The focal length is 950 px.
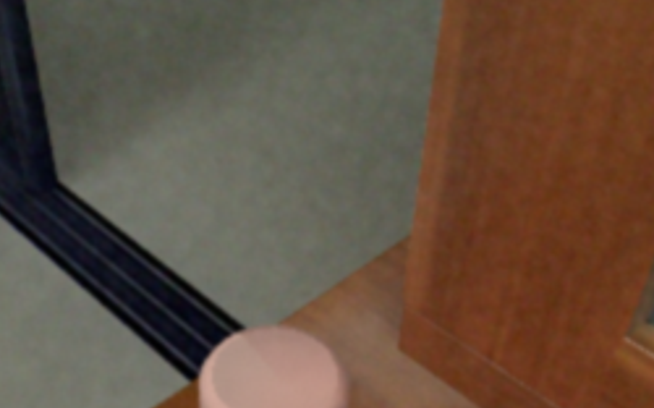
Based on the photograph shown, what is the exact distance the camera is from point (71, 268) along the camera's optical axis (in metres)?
1.60

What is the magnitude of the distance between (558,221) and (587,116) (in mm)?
36

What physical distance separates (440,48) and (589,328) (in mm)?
95

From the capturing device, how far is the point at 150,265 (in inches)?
63.53

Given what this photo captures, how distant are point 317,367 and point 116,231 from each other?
1519mm

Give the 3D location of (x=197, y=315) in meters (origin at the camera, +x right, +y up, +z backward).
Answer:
(-0.211, -0.181, -1.526)

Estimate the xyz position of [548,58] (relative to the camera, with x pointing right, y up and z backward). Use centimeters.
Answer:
(5.8, 3.8, -25.9)

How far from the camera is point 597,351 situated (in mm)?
292

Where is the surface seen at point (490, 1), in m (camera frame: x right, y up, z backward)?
(0.044, 0.054, -0.265)

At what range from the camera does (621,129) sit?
253mm

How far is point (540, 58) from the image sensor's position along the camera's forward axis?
26.1cm

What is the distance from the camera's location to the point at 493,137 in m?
0.28

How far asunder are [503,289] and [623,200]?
0.197 feet

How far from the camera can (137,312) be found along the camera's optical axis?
152.4 cm

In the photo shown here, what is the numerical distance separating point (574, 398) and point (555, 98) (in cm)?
10.3

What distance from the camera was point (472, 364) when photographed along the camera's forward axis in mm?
341

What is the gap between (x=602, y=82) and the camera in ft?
0.82
